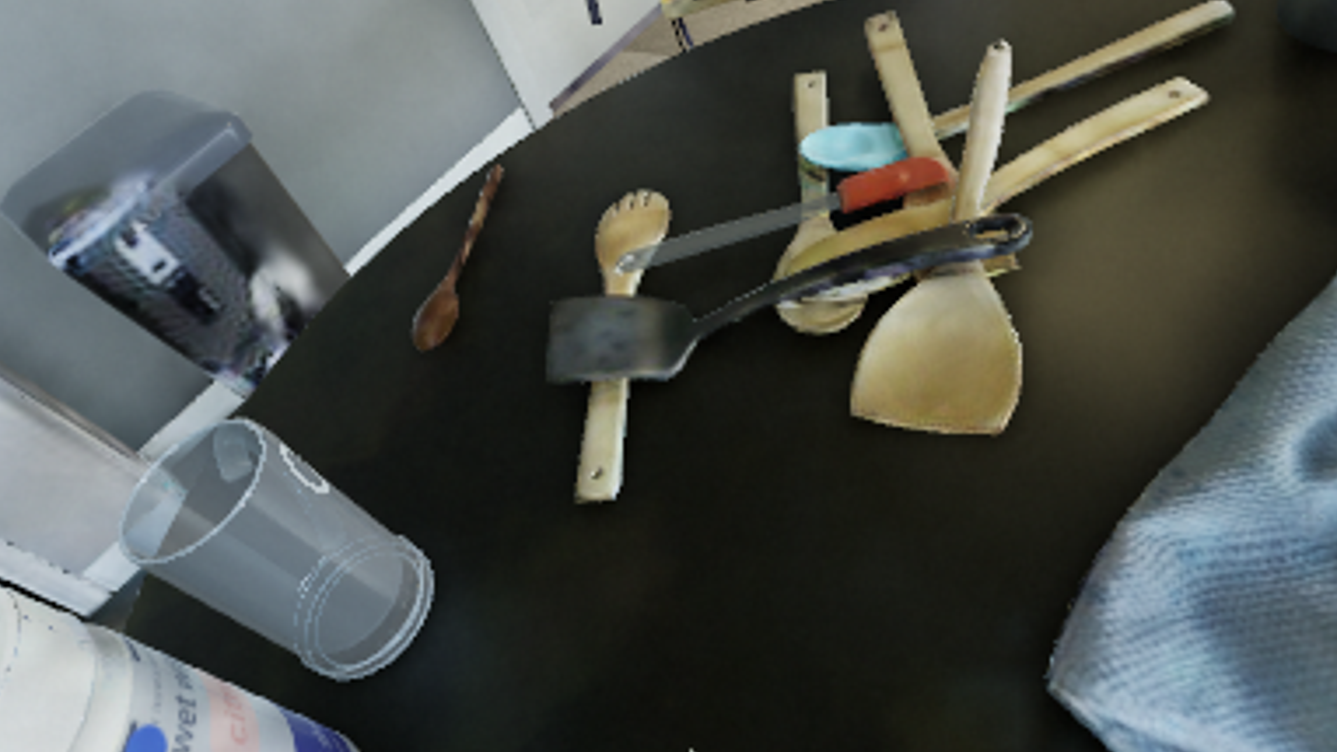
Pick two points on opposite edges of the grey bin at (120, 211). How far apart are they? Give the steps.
Actual span ≈ 36.9 cm
Opposite edges: (115, 307), (251, 146)
Apparent span = sqrt((251 - 115)^2 + (307 - 146)^2) = 211 px
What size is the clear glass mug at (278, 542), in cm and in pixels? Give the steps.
Actual span ≈ 16.9 cm
Opposite edges: (150, 467), (420, 625)
Apparent span = sqrt((420 - 150)^2 + (625 - 467)^2) = 313 px
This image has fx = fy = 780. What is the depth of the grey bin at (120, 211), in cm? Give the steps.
Distance = focal length * actual span / apparent span = 780 * 36.9 / 211 = 136.4 cm
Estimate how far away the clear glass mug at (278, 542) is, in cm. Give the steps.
Distance = focal length * actual span / apparent span = 780 * 16.9 / 313 = 42.1 cm
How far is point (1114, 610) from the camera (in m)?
0.335
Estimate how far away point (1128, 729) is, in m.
0.309
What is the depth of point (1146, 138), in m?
0.514
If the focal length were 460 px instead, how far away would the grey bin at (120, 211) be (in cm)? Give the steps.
Distance = focal length * actual span / apparent span = 460 * 36.9 / 211 = 80.4 cm
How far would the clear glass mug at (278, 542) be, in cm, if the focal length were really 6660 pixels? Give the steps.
Distance = focal length * actual span / apparent span = 6660 * 16.9 / 313 = 359.6 cm
